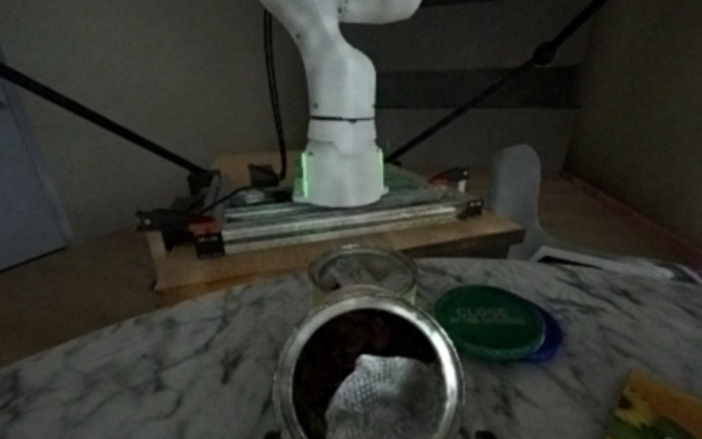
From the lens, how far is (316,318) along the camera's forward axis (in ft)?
0.45

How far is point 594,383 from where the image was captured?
20.6 centimetres

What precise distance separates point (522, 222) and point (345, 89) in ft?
2.85

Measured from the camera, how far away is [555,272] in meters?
0.35

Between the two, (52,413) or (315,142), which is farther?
(315,142)

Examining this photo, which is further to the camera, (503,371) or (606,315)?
(606,315)

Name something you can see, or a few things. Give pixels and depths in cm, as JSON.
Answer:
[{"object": "open can", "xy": [368, 423], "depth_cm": 13.9}, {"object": "green plastic can lid", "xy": [488, 321], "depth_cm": 25.1}]

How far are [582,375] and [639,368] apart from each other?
0.154ft

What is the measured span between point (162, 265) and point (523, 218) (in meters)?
1.07

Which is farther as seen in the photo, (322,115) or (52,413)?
(322,115)

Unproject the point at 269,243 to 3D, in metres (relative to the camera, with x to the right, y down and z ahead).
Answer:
(-0.127, 0.039, 0.463)

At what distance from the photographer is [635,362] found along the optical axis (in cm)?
22.4

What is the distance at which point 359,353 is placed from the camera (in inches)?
6.45

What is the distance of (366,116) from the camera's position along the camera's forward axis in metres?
0.48

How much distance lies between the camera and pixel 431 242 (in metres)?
0.49

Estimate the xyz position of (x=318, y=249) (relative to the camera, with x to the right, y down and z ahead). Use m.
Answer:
(-0.052, 0.048, 0.464)

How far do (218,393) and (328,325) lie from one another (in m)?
0.10

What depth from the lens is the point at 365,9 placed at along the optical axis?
0.44 m
